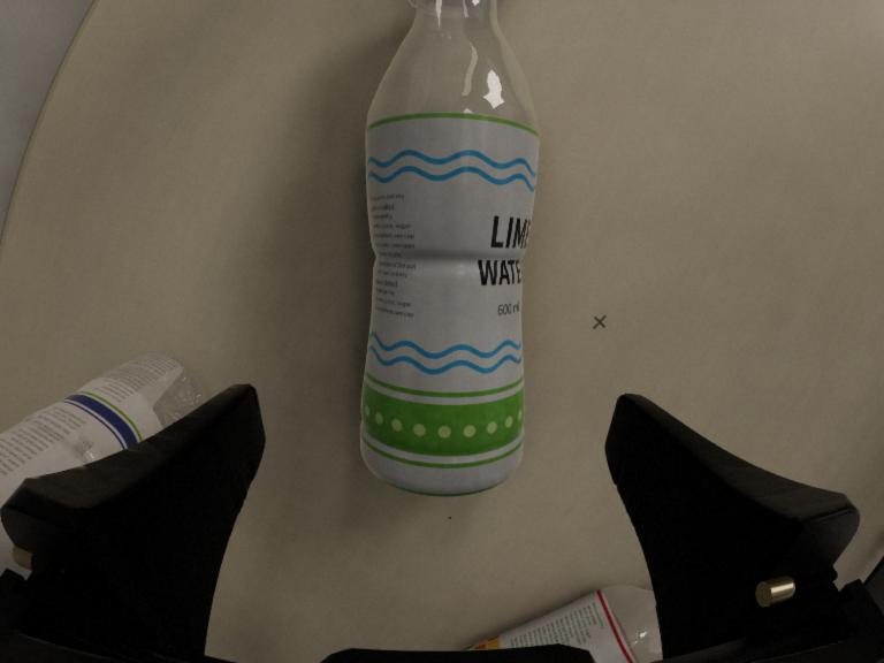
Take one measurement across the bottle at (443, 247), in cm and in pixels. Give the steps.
Actual size ≈ 5.7 cm
Edges: (372, 246), (525, 249)
Size in the image = √((525 − 372)² + (249 − 246)²) = 153 px
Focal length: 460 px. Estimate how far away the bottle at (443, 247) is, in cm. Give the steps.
Depth = focal length × actual size / size in the image = 460 × 5.7 / 153 = 17.1 cm
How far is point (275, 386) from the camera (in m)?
0.230
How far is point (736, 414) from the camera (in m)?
0.238
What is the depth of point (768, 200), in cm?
21.0
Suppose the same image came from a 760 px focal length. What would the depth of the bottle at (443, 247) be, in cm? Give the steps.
Depth = focal length × actual size / size in the image = 760 × 5.7 / 153 = 28.3 cm
